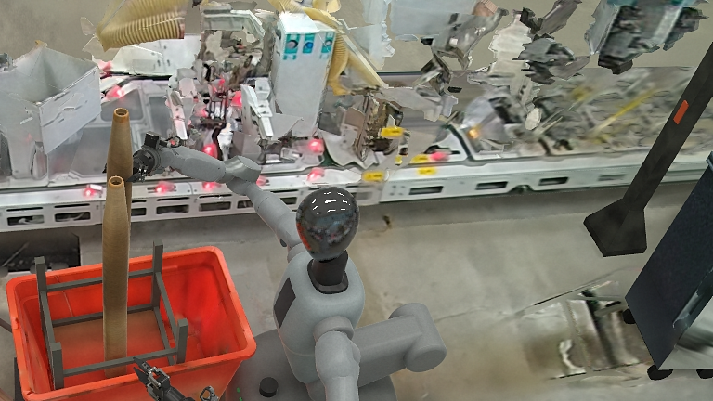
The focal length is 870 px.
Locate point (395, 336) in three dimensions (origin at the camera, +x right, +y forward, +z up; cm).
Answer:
(12.9, 283.9, -44.5)

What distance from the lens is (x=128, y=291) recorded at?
2.91m

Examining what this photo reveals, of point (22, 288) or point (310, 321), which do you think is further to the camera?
point (22, 288)

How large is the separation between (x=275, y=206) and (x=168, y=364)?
0.63 m

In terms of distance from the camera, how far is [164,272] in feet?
9.62

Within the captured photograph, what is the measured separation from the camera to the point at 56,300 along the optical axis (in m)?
2.81

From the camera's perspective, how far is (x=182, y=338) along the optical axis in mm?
2580

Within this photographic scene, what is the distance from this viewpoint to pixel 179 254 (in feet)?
9.58

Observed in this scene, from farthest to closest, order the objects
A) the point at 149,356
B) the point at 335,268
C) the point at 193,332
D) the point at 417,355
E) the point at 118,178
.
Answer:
the point at 193,332 → the point at 417,355 → the point at 149,356 → the point at 335,268 → the point at 118,178

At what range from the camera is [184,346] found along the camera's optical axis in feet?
8.58

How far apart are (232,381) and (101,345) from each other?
44.3 centimetres

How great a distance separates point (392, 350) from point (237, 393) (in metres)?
0.54

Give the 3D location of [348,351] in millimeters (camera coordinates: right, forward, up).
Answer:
(-22, 2375, -413)

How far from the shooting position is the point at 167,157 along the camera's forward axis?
102.19 inches

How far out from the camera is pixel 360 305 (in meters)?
2.49

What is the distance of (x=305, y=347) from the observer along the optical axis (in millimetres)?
2542

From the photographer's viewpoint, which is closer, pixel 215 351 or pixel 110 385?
pixel 110 385

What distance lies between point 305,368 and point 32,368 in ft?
2.67

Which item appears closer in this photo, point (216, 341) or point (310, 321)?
point (310, 321)

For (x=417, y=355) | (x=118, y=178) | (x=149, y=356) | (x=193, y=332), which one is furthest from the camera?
(x=193, y=332)

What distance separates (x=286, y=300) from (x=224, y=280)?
1.405 feet

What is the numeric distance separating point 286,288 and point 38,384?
2.661 ft

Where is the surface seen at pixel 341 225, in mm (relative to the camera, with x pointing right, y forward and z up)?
(-40, 2277, -64)
